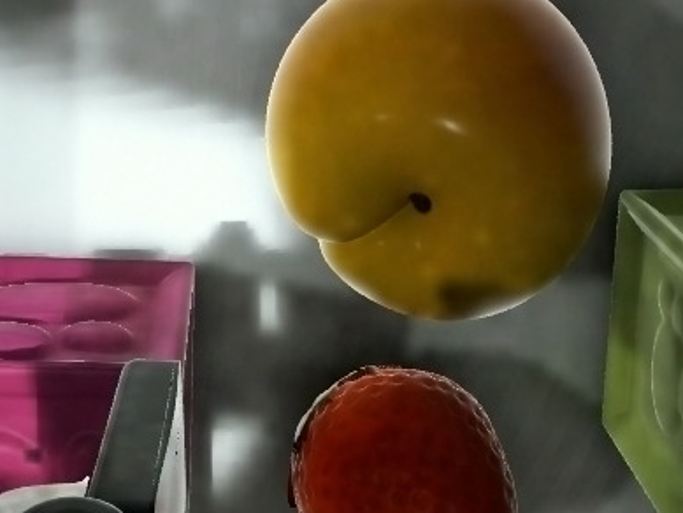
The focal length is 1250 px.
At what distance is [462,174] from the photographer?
0.636 ft

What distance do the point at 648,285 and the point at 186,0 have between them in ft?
0.352

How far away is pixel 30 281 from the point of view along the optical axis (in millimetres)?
249

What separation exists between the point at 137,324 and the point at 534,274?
7.6 cm

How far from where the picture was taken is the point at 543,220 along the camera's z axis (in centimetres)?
19.9

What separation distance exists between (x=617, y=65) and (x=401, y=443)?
0.086 m

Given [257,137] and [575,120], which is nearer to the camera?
[575,120]

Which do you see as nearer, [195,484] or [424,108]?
[424,108]

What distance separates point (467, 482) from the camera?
23.3 centimetres

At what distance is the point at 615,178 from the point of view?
0.848ft

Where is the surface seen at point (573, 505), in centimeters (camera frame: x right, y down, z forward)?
(5.2, 5.6, 28.4)

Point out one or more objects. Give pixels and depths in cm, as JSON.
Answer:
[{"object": "red strawberry", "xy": [406, 454], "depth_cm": 23.2}, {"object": "yellow-orange fruit", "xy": [481, 158], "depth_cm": 19.2}]

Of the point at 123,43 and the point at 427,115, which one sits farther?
the point at 123,43

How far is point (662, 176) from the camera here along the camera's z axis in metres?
0.259

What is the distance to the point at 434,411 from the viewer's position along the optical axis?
0.779ft

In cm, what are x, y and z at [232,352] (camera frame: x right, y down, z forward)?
(-2.3, 2.0, 26.5)

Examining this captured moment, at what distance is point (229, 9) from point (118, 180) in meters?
0.041

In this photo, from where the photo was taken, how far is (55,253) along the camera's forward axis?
25.5 centimetres
